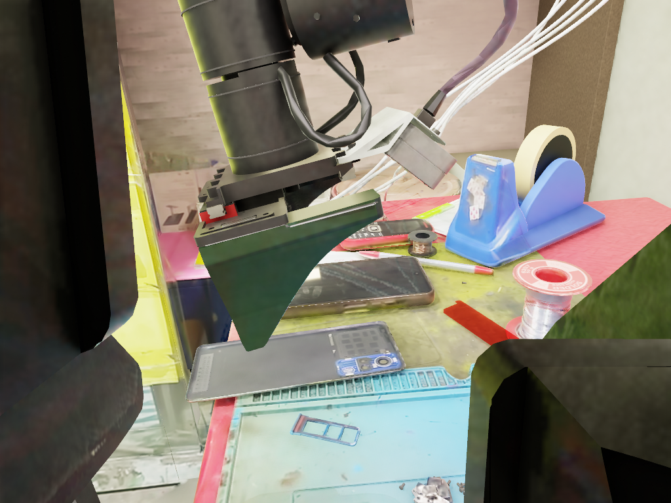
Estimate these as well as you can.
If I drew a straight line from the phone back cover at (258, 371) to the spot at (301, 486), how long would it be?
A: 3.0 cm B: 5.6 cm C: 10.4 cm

C: 10.4 cm

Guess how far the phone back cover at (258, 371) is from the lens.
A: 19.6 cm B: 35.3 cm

B: 35.3 cm

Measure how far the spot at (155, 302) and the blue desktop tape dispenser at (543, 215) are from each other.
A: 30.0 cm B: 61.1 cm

B: 61.1 cm

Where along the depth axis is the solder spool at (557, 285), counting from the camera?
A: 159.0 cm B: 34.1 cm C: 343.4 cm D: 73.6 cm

B: 34.1 cm

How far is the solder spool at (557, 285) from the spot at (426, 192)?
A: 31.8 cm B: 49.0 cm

B: 49.0 cm

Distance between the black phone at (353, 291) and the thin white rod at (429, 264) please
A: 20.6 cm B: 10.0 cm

B: 10.0 cm

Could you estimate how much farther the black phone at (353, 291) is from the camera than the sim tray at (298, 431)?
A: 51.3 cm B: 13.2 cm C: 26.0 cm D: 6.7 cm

B: 13.2 cm

